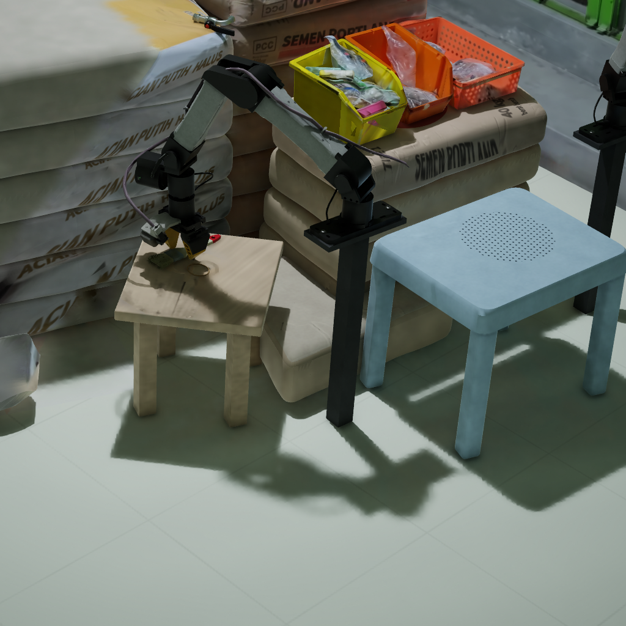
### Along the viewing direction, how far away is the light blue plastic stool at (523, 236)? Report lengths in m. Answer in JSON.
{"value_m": 3.74}

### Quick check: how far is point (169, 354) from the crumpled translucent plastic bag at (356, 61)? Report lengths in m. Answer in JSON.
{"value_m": 0.79}

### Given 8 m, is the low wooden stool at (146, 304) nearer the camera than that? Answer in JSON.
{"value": true}

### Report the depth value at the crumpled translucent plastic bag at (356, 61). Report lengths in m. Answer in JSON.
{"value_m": 3.82}

